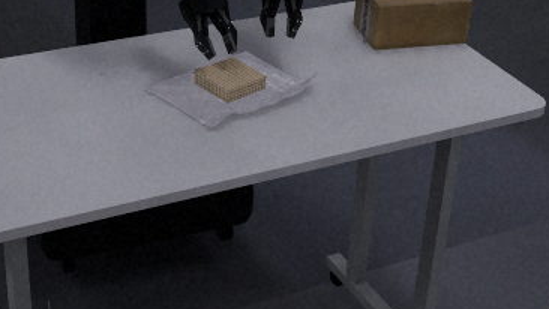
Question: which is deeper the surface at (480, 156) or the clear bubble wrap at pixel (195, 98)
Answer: surface at (480, 156)

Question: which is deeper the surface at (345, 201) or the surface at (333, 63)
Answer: surface at (345, 201)

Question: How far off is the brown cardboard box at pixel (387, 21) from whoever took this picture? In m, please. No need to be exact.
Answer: 2.4

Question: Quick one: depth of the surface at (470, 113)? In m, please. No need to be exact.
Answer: 2.2

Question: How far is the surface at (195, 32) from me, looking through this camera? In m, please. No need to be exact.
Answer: 2.2

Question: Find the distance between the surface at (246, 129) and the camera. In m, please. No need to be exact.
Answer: 2.1

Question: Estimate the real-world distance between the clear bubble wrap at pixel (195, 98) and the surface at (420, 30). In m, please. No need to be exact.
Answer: 0.6

